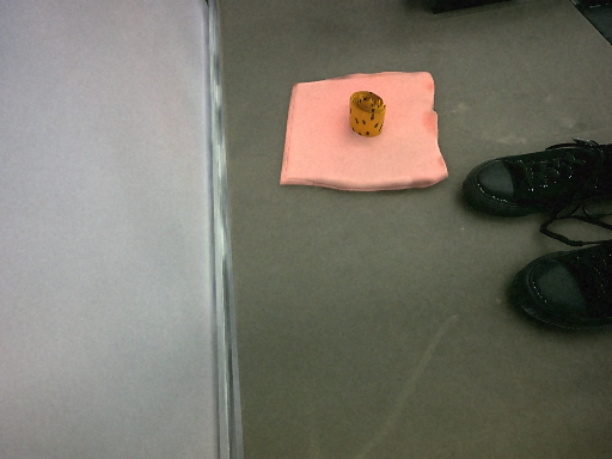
Give the depth of the black shoe seen at (563,283) relative to the camera.
35.9cm.

Give the depth of the pink folded cloth relative to the camera.
49.9cm.

Give the depth of the yellow spotted cylinder relative to the camera.
49.9cm.

Give the depth of the lace seen at (563,238) relative to the camera.
39.9cm.

The yellow spotted cylinder width?
5.6cm.

